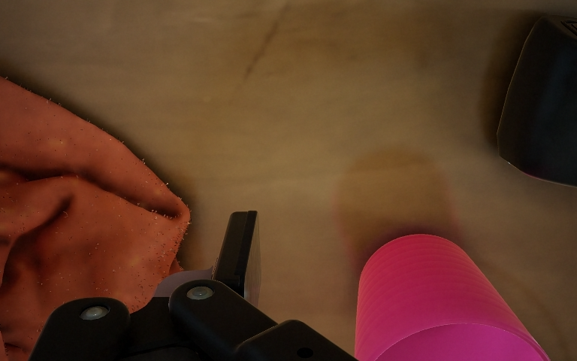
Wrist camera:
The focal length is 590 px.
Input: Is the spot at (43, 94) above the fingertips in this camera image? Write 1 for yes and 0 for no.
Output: 1.
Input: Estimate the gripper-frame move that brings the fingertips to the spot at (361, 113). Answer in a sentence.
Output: The displacement from the fingertips to the spot at (361, 113) in the end-effector frame is 0.6 cm left, 0.3 cm up and 10.8 cm forward.
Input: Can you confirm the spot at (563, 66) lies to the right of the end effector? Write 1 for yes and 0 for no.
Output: 1
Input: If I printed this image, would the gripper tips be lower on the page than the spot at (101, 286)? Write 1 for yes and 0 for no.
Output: 0.
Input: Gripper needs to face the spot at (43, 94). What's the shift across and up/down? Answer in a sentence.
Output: The sideways and vertical offset from the gripper's axis to the spot at (43, 94) is 14.9 cm left and 1.1 cm up.
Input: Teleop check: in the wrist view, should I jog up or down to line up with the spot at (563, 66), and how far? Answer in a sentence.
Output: According to the wrist camera, the spot at (563, 66) sits relative to the claw's center line at 3.2 cm up.
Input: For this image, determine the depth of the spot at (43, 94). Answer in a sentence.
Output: From the lens, the spot at (43, 94) is about 26.7 cm away.
